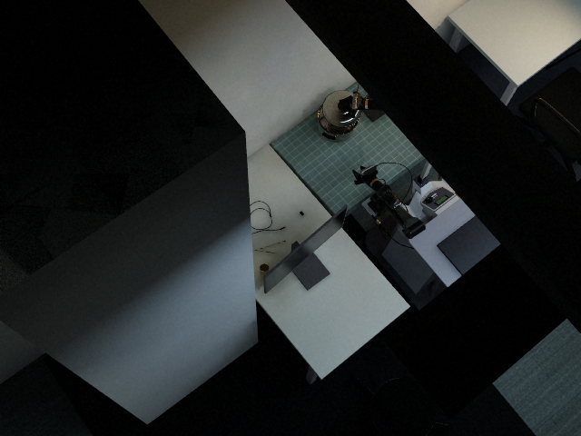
* **range to the surface at (324,194) (m):** 4.3
* **closer to camera (the surface at (204,278) vs the monitor @ (311,272)):** surface at (204,278)
* **the surface at (536,291) z-depth (m):** 2.6
* **the surface at (454,223) to the surface at (169,4) depth separation (m):** 1.5
* **the surface at (574,158) z distance from camera (m):** 4.8
* **the surface at (454,223) ↔ the monitor @ (311,272) distance (m):** 0.8
* **the surface at (273,24) camera range (m):** 3.4
